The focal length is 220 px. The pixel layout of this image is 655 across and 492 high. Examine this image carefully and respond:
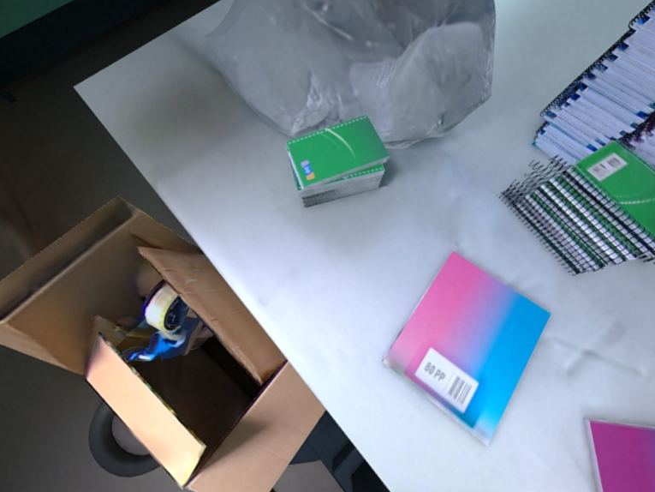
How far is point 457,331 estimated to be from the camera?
30.9 centimetres

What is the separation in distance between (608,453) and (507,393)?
121 millimetres

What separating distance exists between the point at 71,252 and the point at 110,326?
0.148m

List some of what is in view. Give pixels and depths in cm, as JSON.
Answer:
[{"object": "green notebook", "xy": [357, 143], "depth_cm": 32.4}, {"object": "bound notebook", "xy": [618, 176], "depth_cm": 27.0}, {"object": "tape roll", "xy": [157, 305], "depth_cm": 34.8}]

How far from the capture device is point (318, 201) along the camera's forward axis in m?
0.369

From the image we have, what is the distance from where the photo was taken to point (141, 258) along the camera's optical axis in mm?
424

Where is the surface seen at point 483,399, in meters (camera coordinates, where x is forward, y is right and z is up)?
(0.285, 0.202, -0.196)

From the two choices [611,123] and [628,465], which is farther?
[611,123]

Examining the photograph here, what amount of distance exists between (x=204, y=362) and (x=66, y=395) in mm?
971

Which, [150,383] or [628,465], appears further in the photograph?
[150,383]

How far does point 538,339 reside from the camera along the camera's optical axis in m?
0.301

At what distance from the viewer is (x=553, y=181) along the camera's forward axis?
0.300 metres

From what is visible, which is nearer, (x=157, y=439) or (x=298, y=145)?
(x=298, y=145)

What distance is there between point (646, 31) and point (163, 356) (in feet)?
2.531

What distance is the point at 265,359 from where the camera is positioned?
338 millimetres

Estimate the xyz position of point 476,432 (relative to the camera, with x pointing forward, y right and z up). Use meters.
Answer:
(0.276, 0.187, -0.231)

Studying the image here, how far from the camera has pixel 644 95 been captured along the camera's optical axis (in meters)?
0.272

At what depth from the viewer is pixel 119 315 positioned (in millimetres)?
425
